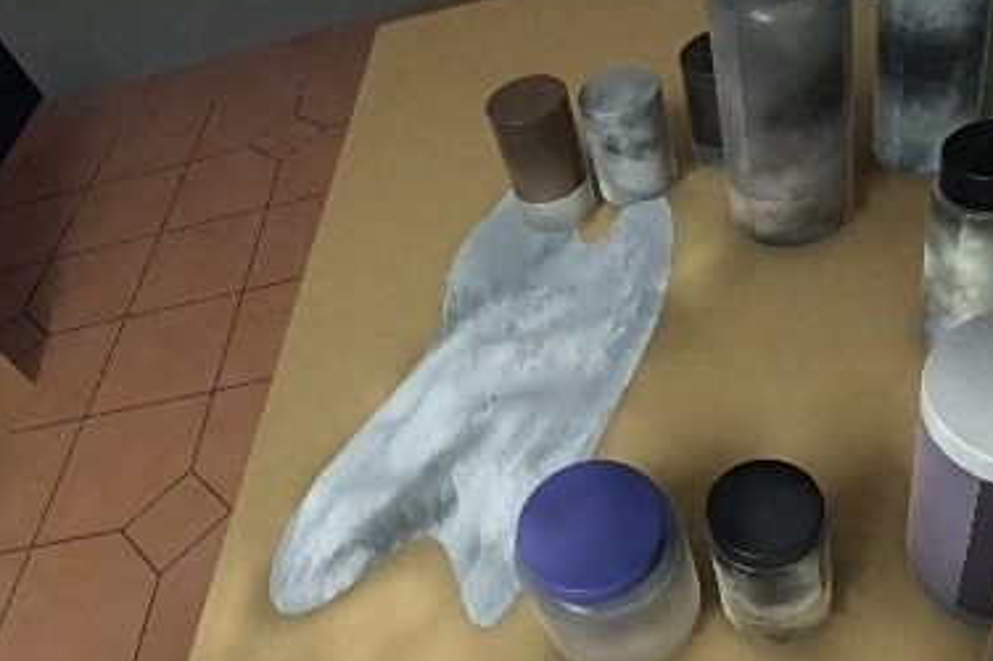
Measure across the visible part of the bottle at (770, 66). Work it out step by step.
Real size ≈ 8.2 cm
Edges: (713, 66), (853, 66)
Apparent size = 853 - 713 = 140 px
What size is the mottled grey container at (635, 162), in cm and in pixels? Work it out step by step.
Real size ≈ 9.8 cm
Edges: (613, 68), (646, 200)
Apparent size = sqrt((646 - 613)^2 + (200 - 68)^2) = 136 px
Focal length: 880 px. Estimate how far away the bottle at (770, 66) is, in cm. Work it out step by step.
Distance = focal length * real size / apparent size = 880 * 8.2 / 140 = 51.5 cm
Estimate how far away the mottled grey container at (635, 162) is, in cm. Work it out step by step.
Distance = focal length * real size / apparent size = 880 * 9.8 / 136 = 63.4 cm
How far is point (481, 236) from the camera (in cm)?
65.5
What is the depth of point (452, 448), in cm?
54.5
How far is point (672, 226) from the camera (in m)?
0.647
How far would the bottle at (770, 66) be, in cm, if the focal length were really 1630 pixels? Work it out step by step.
Distance = focal length * real size / apparent size = 1630 * 8.2 / 140 = 95.5 cm
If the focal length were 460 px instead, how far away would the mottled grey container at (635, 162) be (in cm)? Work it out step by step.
Distance = focal length * real size / apparent size = 460 * 9.8 / 136 = 33.1 cm
